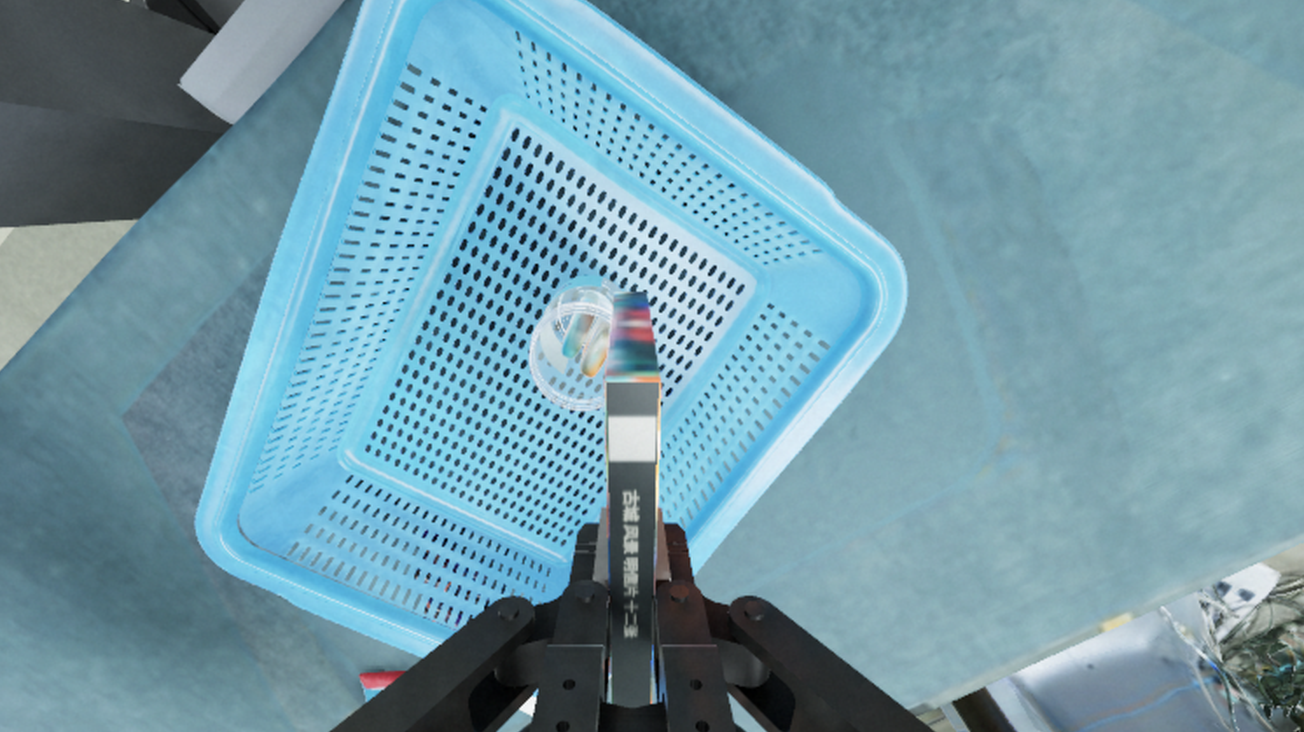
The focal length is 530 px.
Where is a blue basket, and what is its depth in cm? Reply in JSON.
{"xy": [472, 51], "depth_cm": 24.8}
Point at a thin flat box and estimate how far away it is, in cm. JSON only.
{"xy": [638, 530], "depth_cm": 13.1}
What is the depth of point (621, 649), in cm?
15.0
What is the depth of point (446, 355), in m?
0.360
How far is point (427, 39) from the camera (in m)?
0.222
